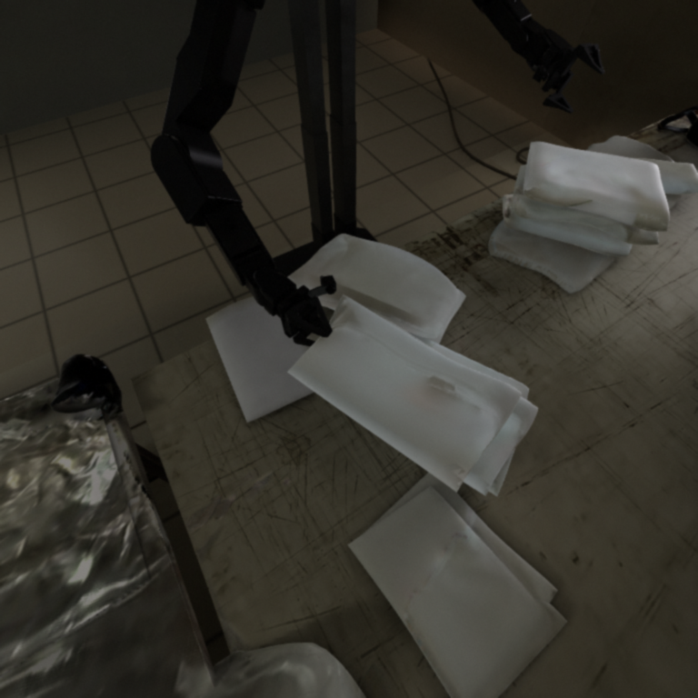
Not the pixel distance, the real one: how far is the spot at pixel x=175, y=112 from the white sheet @ x=567, y=274?
=> 99.1 centimeters.
If I'm looking through this camera, how far away is the spot at pixel x=214, y=373?
=> 87.9 centimeters.
If I'm looking through this camera, how far away is the white sheet @ x=567, y=274?
=> 101.3 centimeters.
Tell me the distance from the camera to the spot at pixel x=210, y=532.
=> 70.7 centimeters.
Between the spot at pixel x=494, y=567 and the spot at pixel x=349, y=123, what's closest to the camera?
=> The spot at pixel x=494, y=567.
depth of the spot at pixel x=520, y=670
=> 57.5 centimeters.
The spot at pixel x=175, y=112 — depth?
=> 71.5 centimeters.
Depth to the spot at pixel x=256, y=656, please.
=> 58.7 centimeters.
